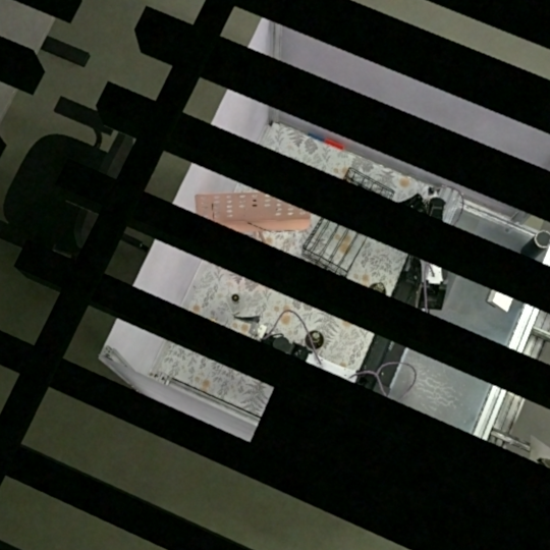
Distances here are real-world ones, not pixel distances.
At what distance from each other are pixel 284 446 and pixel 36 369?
0.411 meters

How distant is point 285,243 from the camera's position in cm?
384.5

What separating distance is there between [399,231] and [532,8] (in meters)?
0.464

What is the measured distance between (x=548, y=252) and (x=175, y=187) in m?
2.283

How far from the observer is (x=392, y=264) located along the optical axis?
3831 mm

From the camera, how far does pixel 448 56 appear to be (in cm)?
166.8

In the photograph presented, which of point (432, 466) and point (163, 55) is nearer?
point (432, 466)

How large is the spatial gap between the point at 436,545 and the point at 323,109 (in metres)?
0.733

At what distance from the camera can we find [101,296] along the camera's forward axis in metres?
1.568

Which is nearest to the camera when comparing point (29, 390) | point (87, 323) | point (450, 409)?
point (29, 390)

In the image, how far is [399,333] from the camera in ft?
5.135

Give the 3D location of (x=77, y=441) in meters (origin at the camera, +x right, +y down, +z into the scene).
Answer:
(-0.898, 0.759, 4.411)

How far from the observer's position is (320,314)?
12.412ft

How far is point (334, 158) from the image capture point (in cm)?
392.7

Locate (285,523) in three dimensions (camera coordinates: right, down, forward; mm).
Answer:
(48, 1111, 4341)

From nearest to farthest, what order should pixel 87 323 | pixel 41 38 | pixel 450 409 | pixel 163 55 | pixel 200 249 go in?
pixel 200 249, pixel 163 55, pixel 450 409, pixel 41 38, pixel 87 323

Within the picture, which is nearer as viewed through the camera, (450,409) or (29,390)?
(29,390)

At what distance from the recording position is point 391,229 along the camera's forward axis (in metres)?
1.598

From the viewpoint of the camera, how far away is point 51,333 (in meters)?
1.513

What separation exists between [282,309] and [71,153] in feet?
3.946

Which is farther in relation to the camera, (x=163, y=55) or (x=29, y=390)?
(x=163, y=55)

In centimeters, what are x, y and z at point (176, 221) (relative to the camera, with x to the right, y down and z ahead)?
(-16.1, -8.8, 159.7)

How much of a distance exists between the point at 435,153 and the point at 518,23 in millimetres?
311
